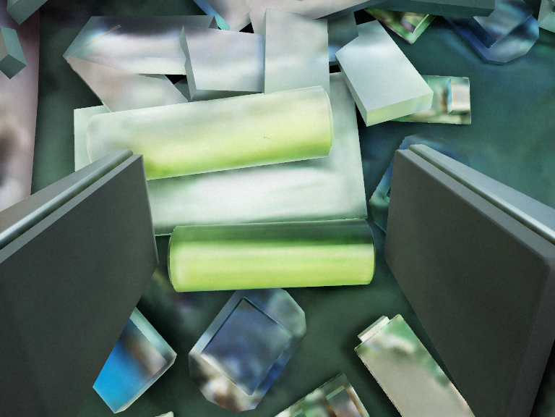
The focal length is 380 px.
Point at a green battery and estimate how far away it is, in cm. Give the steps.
Position in the image: (286, 245)
Opposite edges: (167, 259), (375, 251)
Apparent size = √((375 - 167)² + (259 - 251)²) = 208 px
Real size ≈ 4.9 cm
Distance from the camera = focal length × real size / apparent size = 380 × 4.9 / 208 = 9.0 cm
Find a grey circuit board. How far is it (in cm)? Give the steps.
Position in the image: (413, 397)
Opposite edges: (388, 396), (435, 361)
Apparent size = √((435 - 388)² + (396 - 361)²) = 59 px
Real size ≈ 1.5 cm
Distance from the camera = focal length × real size / apparent size = 380 × 1.5 / 59 = 9.7 cm
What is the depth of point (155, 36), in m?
0.10
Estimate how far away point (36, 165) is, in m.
0.11
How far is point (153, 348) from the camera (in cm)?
8.7
